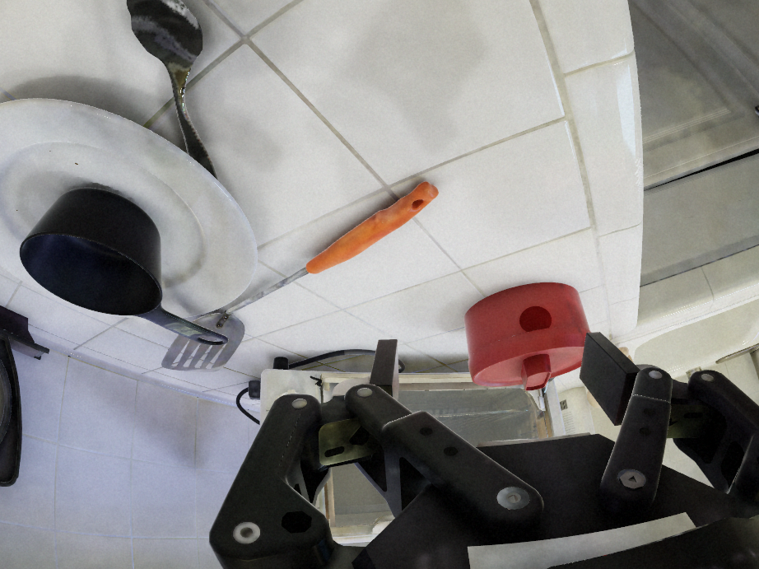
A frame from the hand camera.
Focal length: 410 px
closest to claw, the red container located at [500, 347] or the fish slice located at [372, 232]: The fish slice
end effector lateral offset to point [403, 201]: Left 0.038 m
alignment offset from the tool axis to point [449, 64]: Left 0.017 m / up 0.118 m
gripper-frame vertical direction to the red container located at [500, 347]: Down
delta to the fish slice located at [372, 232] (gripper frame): Left 0.056 m / up 0.036 m / forward 0.074 m
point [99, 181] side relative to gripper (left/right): Left
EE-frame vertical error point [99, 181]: Up 0.078 m
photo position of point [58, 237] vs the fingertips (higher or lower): Higher
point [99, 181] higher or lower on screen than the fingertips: Higher
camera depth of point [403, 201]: 0.221 m
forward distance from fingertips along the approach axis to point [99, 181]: 0.021 m
